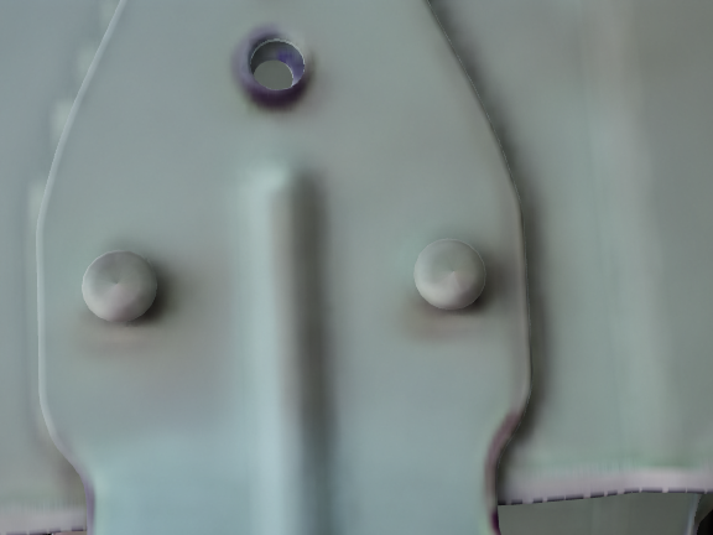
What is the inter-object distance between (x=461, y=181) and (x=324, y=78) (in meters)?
0.018

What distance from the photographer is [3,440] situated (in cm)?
11.2

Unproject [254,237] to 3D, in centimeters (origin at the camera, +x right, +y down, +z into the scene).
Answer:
(-1.1, -0.3, 11.4)

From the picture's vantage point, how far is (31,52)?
117mm

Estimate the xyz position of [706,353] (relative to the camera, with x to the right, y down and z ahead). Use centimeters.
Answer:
(3.7, 0.9, 11.8)

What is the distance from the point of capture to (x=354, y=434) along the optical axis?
0.113m

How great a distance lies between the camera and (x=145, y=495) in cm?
11.0

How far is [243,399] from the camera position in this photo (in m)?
0.112

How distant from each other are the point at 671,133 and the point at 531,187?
0.016 meters

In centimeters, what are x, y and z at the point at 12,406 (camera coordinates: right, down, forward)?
(-3.5, 1.4, 11.2)

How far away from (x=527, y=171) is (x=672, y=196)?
0.051 feet

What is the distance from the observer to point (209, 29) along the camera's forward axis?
117 mm

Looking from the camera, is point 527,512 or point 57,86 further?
point 527,512

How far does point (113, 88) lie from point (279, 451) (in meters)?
0.042

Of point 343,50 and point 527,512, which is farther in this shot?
point 527,512

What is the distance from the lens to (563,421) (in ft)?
0.384

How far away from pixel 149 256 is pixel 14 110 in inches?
0.85

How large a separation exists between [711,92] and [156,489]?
0.072 meters

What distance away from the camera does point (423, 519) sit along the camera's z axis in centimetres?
11.3

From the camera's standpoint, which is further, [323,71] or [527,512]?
[527,512]

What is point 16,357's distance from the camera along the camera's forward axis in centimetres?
11.3
